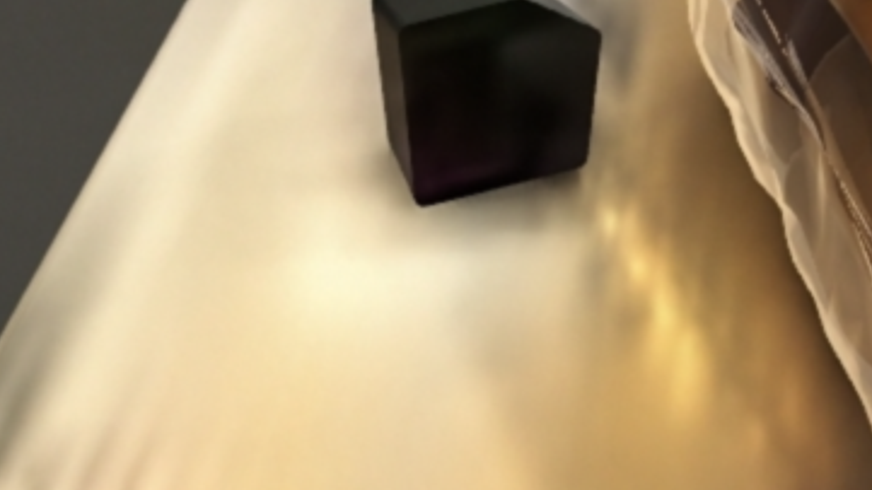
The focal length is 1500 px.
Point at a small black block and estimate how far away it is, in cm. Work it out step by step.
Position in the image: (455, 107)
Edges: (384, 102), (601, 50)
Apparent span = sqrt((601 - 384)**2 + (102 - 50)**2) = 223 px
Physical span ~ 3.9 cm
Depth = focal length * physical span / apparent span = 1500 * 3.9 / 223 = 26.2 cm
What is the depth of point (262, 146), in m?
0.286
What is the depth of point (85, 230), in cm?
27.2
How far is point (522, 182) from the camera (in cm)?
26.6
